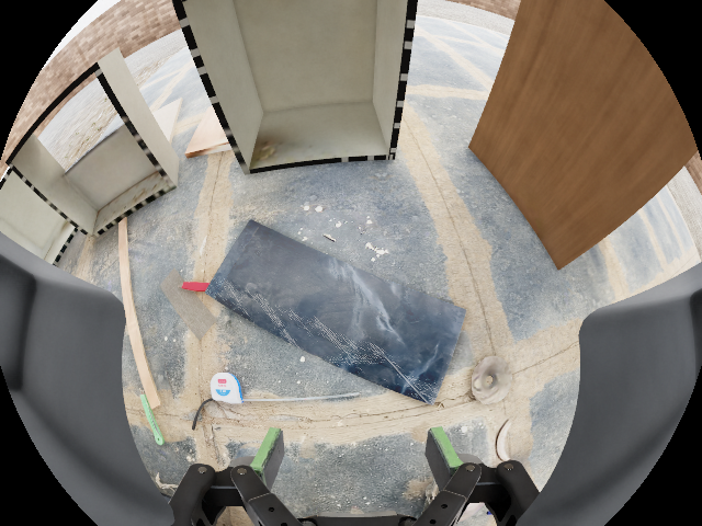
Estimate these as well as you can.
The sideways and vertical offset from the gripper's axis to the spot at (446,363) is 17.9 cm right and 7.0 cm down.
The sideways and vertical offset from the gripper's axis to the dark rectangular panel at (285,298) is 13.4 cm left and 5.0 cm up.
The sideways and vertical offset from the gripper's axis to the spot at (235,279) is 24.8 cm left and 8.5 cm up.
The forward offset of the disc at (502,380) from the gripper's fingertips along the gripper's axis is 27.7 cm.
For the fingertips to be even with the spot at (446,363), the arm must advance 29.3 cm.
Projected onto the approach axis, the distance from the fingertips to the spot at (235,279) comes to 35.7 cm.
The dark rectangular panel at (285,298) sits 49.3 cm from the camera.
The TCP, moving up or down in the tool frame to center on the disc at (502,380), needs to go 12.1 cm down.
